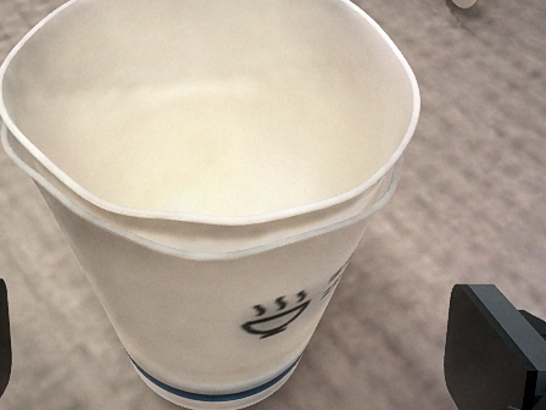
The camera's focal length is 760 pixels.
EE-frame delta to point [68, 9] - 1.3 in to the left, then 2.3 in up, then 0.9 in forward
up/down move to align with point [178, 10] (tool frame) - 2.3 in up
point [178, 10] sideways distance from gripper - 0.4 in to the left
